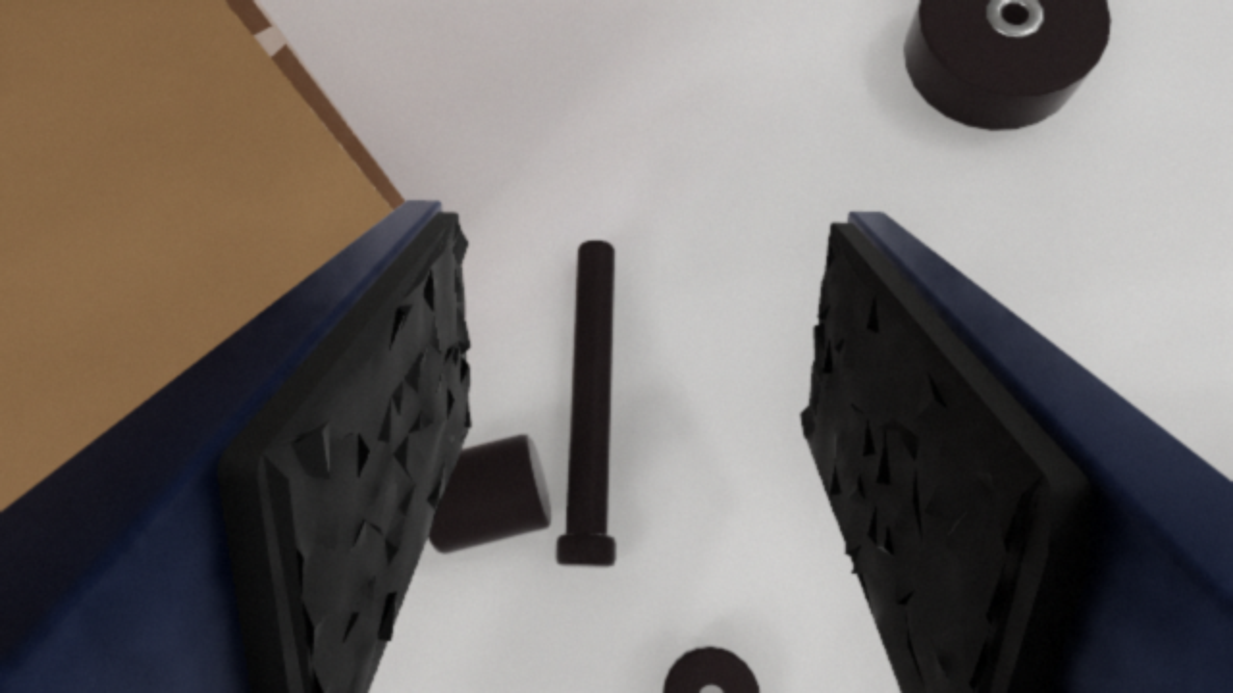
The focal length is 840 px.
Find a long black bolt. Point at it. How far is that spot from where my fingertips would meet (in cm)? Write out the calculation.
Where the fingertips would meet: at (640, 328), depth: about 9.2 cm
Long black bolt: at (588, 538), depth: about 10.7 cm
Forward = object depth - fingertip depth = 10.7 - 9.2 = 1.5 cm
Right of the fingertips: about -0.6 cm
Down from the fingertips: about 2.6 cm
Straight-line distance = sqrt(forward^2 + right^2 + down^2) = sqrt(1.5^2 + (-0.6)^2 + 2.6^2) = 3.1 cm
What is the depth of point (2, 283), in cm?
8.3
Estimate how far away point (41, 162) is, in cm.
7.4
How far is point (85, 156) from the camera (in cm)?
7.6
